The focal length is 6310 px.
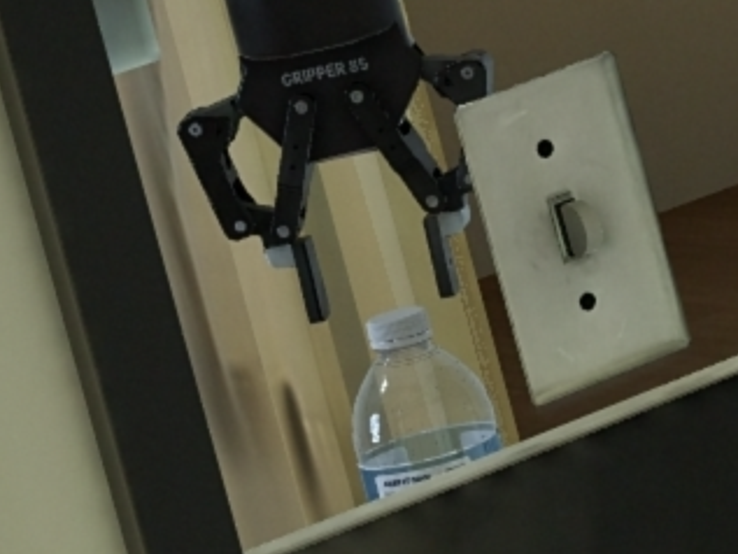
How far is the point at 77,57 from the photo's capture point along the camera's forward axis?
2057 mm

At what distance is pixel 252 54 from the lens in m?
2.767

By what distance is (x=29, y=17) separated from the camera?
6.718 feet

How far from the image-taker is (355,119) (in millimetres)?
2781

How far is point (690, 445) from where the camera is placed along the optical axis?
234.9 centimetres
